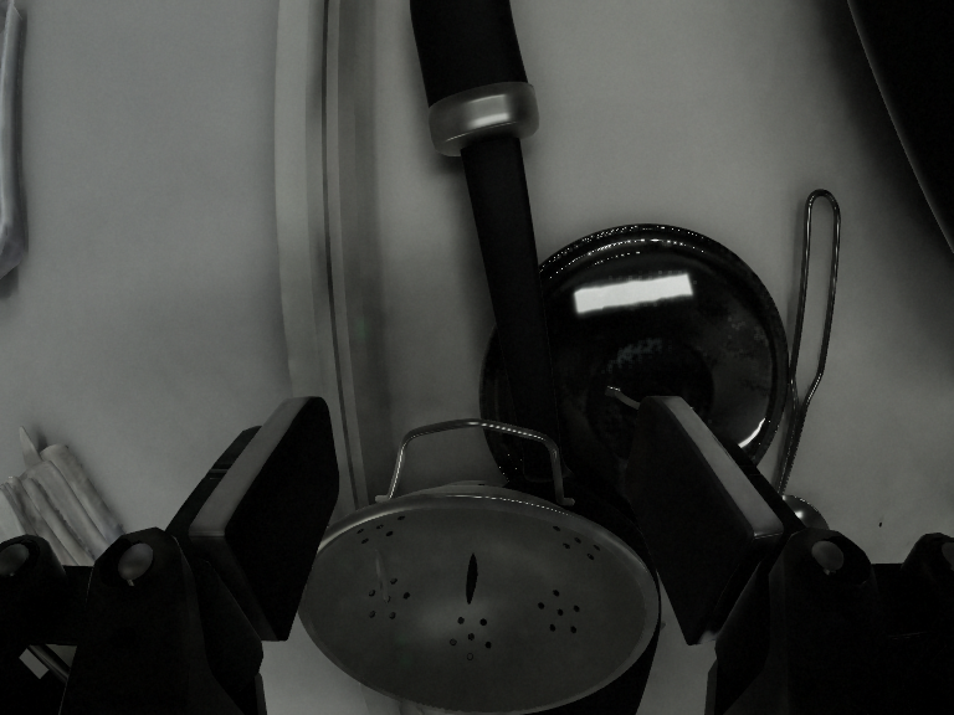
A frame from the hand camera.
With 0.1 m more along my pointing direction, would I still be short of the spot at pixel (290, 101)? no
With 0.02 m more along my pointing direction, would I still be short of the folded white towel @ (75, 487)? yes
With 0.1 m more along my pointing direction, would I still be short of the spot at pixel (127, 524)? no
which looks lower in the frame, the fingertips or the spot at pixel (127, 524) the spot at pixel (127, 524)
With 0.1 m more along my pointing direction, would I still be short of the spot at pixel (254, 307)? no
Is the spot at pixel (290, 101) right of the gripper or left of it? left
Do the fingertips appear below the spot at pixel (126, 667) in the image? no
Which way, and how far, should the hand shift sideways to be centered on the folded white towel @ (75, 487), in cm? 19.4 cm left
